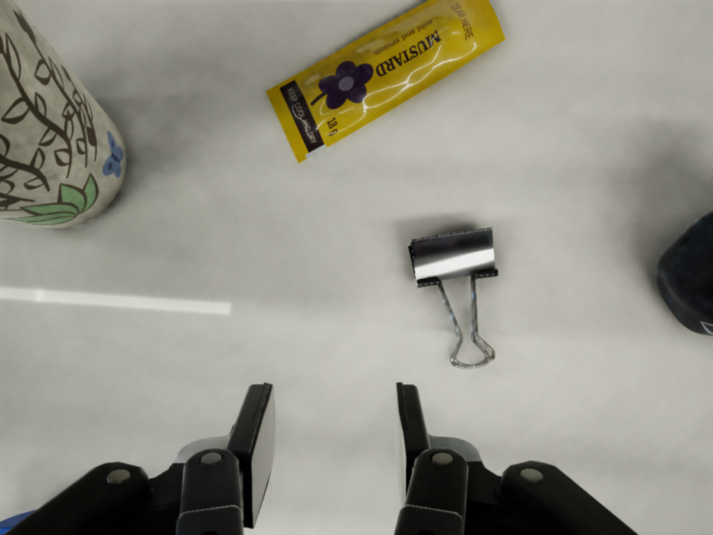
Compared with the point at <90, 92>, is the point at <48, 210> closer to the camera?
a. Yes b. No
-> a. Yes
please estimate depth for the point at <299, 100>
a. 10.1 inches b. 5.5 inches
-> a. 10.1 inches
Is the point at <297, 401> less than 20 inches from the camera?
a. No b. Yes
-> b. Yes
